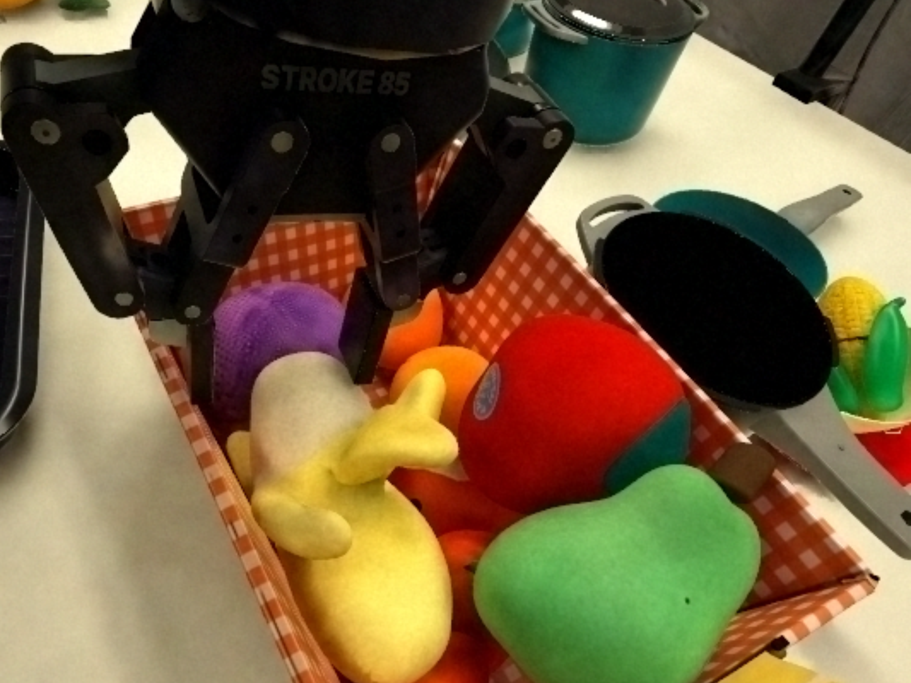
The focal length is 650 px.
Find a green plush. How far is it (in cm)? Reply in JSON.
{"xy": [641, 634], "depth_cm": 17.1}
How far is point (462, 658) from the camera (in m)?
0.216
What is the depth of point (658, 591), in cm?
17.6
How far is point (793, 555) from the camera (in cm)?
22.1
